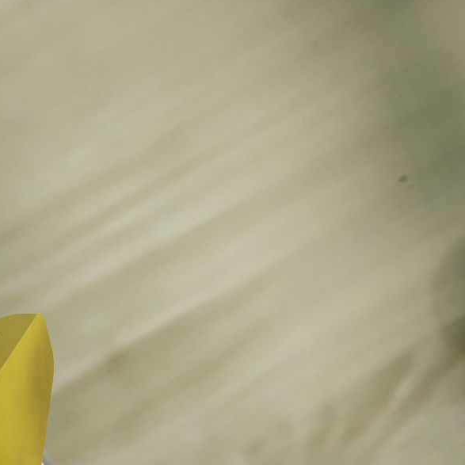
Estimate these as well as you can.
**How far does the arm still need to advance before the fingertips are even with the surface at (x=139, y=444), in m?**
0.130 metres.

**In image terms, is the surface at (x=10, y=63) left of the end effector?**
Yes.

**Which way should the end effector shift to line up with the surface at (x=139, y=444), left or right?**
Left.

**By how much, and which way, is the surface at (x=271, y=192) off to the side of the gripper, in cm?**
Right by 2.4 centimetres.

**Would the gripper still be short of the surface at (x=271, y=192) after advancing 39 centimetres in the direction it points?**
No.

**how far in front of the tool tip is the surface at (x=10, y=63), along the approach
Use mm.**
239 millimetres.

